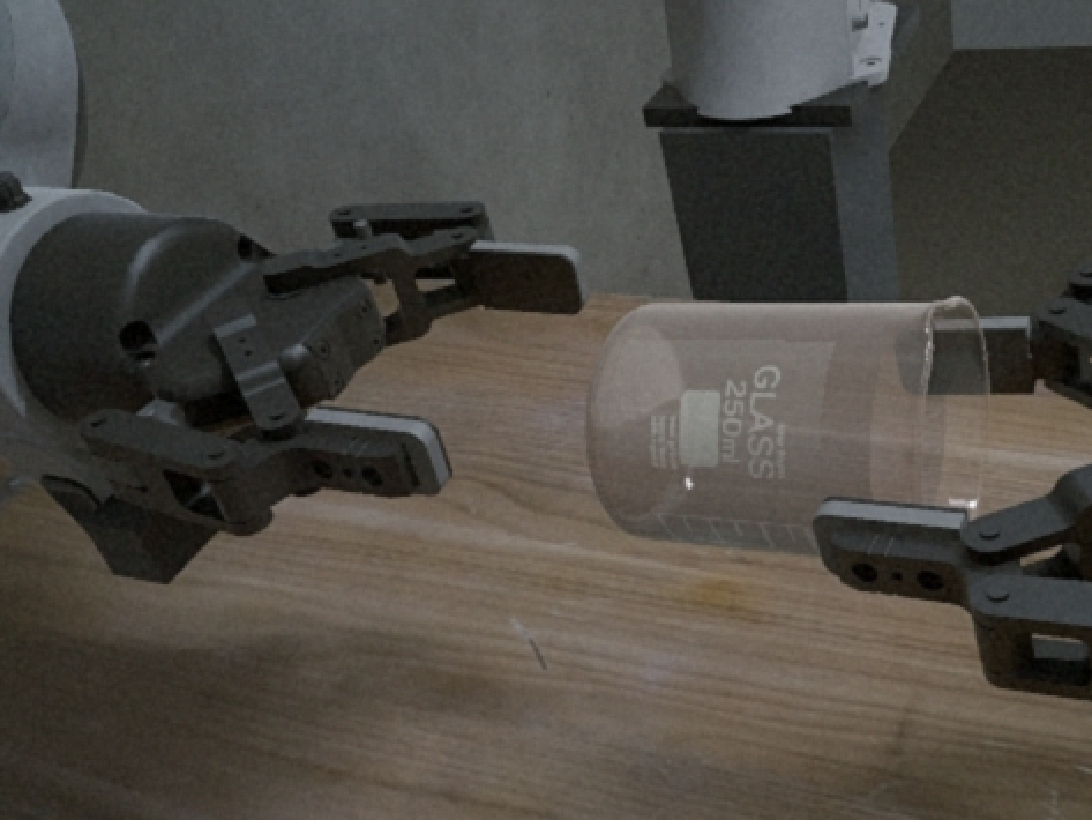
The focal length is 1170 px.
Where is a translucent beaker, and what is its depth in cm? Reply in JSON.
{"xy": [691, 398], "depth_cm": 30.2}
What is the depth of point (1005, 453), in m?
0.55
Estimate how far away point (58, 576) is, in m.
0.61
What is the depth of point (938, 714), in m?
0.44
